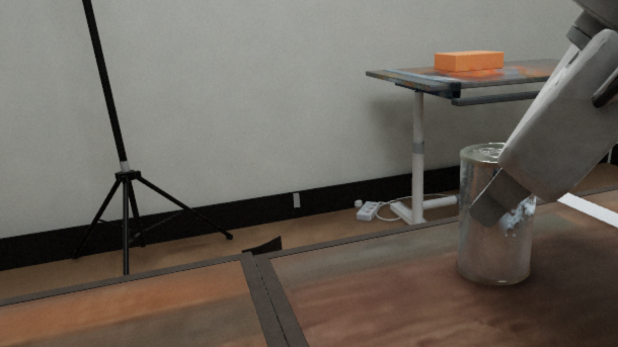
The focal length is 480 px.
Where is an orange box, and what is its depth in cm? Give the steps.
Location: (495, 60)
Endpoints: (434, 63), (503, 58)
Size in pixels = sqrt((503 - 434)**2 + (63 - 58)**2) = 69 px
Actual size ~ 30.3 cm
Depth = focal length * actual size / size in pixels = 480 * 30.3 / 69 = 210.8 cm
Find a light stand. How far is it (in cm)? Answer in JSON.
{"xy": [127, 180], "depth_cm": 180.4}
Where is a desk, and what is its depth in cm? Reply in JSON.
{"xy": [446, 87], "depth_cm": 169.4}
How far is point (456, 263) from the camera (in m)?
0.356
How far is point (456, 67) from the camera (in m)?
2.037
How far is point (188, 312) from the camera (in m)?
0.314
